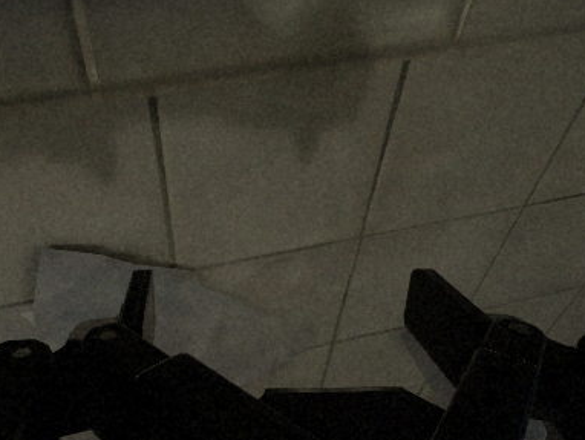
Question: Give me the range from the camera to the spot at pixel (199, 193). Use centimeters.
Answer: Looks like 22.5 cm.

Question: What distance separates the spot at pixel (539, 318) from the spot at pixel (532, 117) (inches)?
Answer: Estimated: 9.6 in.

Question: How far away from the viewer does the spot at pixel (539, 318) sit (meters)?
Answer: It's 0.451 m away.

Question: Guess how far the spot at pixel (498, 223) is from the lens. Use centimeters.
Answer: 32.8 cm or so.

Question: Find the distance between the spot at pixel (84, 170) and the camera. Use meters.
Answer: Looks like 0.194 m.

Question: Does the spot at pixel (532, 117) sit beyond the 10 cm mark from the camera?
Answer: Yes

